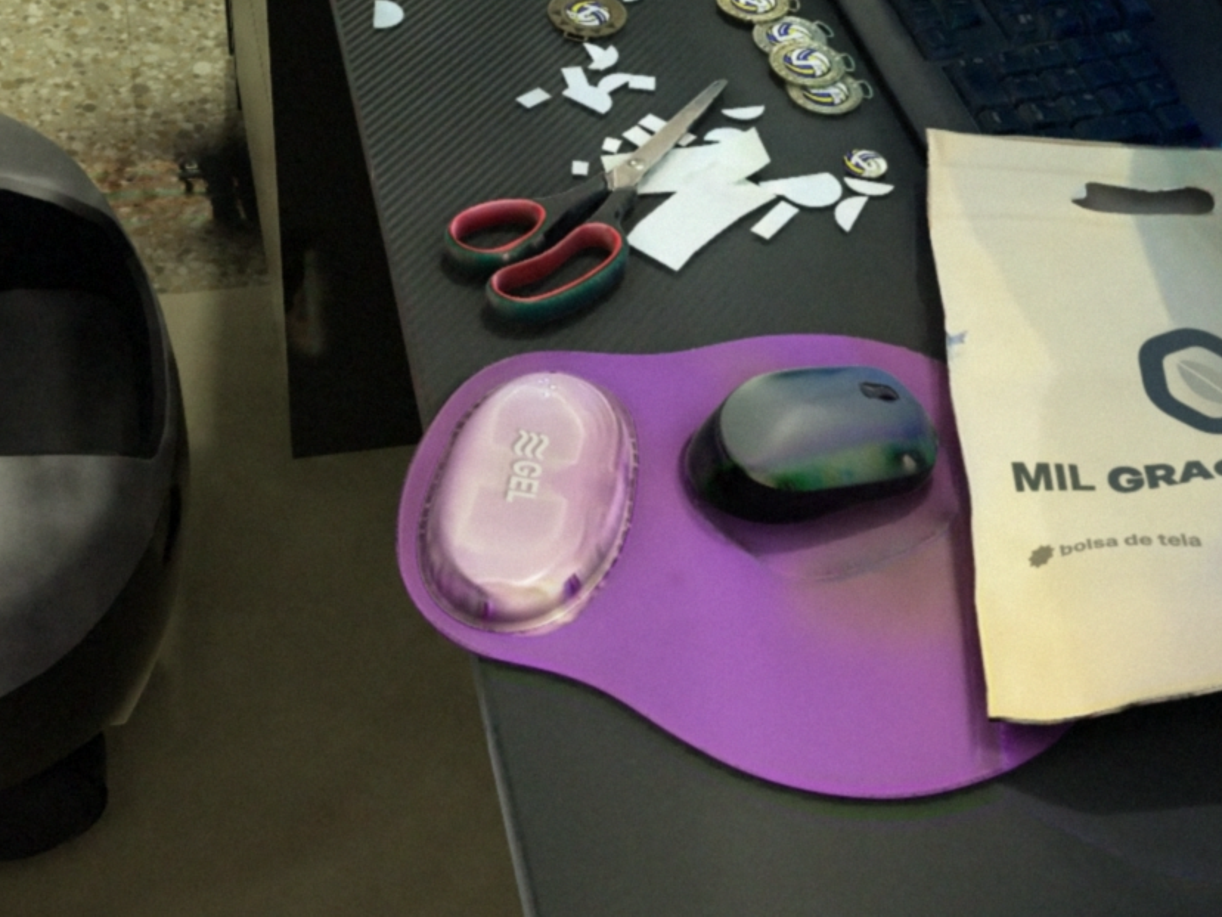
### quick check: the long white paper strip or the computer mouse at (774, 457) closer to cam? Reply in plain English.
Should be the computer mouse.

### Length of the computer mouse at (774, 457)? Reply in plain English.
It comes to about 9 centimetres.

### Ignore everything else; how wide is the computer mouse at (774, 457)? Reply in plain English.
Maybe 6 centimetres.

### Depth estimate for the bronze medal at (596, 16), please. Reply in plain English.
Close to 88 centimetres.

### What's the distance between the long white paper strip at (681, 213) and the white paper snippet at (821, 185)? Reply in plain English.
7 centimetres or so.

